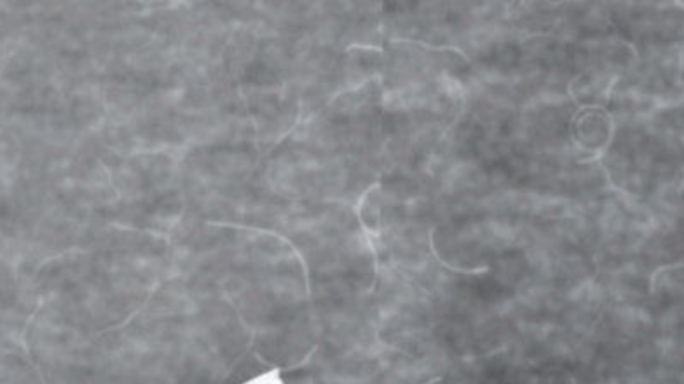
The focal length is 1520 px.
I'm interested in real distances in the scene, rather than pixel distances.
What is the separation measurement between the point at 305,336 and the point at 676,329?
1.33 inches

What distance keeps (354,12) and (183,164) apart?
0.022 m

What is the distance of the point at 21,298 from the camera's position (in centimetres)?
14.4

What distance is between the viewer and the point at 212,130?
14.4 cm

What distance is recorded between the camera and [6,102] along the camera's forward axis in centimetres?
14.7

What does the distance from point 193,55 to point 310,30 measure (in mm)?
12

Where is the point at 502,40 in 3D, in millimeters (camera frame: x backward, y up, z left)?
(-143, 14, -15)

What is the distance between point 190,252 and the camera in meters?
0.143

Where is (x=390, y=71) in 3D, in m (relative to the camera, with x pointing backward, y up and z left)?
(-0.144, 0.011, -0.005)

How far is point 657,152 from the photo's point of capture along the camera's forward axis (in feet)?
0.461

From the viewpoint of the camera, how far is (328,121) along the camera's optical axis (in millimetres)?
144

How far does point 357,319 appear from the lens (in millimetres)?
141

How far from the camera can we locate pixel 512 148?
0.465 ft

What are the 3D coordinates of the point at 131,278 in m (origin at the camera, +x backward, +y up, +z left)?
(-0.143, -0.008, 0.020)

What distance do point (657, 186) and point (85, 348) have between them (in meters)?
0.055

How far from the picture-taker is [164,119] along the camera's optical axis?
5.71 inches
